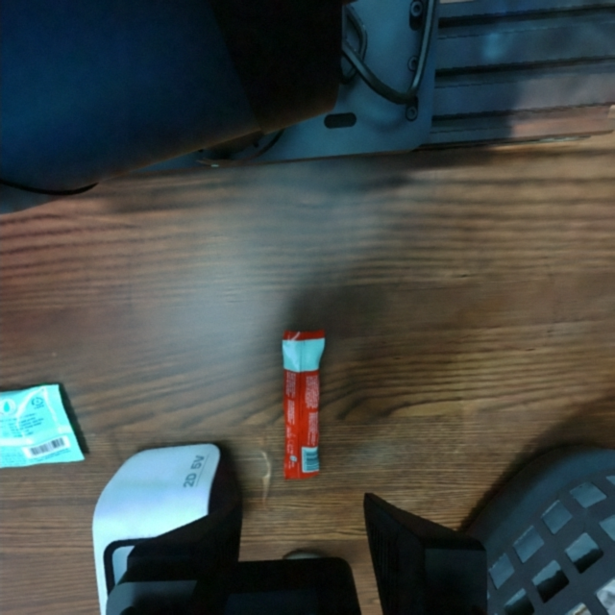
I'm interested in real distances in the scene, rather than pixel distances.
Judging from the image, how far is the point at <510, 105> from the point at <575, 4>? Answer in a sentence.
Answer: They're about 4.5 centimeters apart.
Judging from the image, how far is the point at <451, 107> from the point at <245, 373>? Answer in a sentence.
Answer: They're about 21.9 centimeters apart.
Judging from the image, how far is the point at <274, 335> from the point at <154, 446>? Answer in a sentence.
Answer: They're about 16.2 centimeters apart.
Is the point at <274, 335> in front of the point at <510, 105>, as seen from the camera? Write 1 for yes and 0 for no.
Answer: 0
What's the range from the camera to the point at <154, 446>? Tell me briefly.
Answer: About 25.0 centimeters from the camera.
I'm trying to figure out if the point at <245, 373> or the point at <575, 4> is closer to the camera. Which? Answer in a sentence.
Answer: The point at <575, 4> is nearer the lens.
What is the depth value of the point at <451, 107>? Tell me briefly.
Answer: About 14.3 centimeters.
